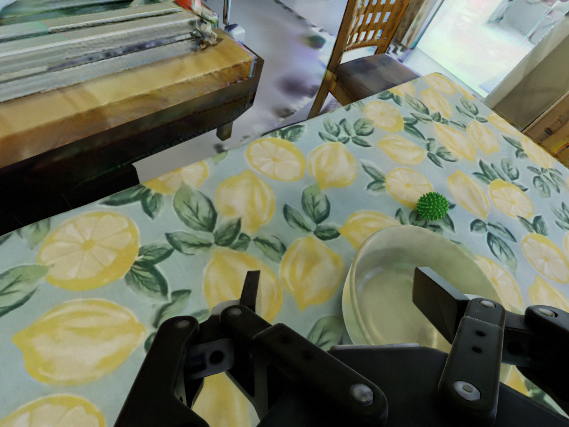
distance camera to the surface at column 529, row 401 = 0.073 meters
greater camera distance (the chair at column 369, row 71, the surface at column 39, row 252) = The chair at column 369, row 71
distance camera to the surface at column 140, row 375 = 0.080 meters
